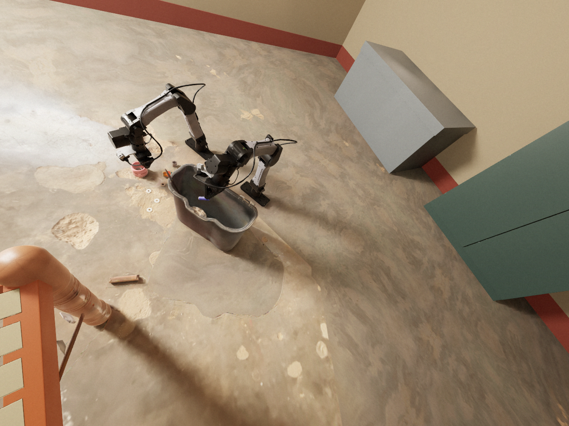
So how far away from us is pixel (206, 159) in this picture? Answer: 1.381 meters
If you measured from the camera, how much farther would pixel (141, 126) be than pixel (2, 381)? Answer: 0.601 meters
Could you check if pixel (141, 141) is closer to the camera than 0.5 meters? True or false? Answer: False
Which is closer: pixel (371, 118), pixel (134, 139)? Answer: Pixel (134, 139)
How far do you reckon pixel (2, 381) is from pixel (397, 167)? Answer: 2.349 meters
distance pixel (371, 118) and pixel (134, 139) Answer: 1.986 meters
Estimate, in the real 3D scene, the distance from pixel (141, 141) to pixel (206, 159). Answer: 0.398 meters
